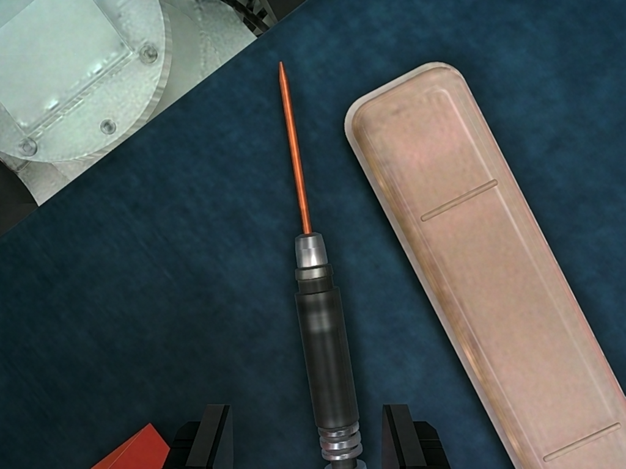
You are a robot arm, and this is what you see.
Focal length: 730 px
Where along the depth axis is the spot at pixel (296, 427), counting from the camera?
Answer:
294 millimetres
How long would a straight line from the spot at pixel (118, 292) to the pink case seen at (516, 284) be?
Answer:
155 millimetres
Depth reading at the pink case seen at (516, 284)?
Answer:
260 millimetres
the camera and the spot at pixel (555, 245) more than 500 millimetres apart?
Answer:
nope
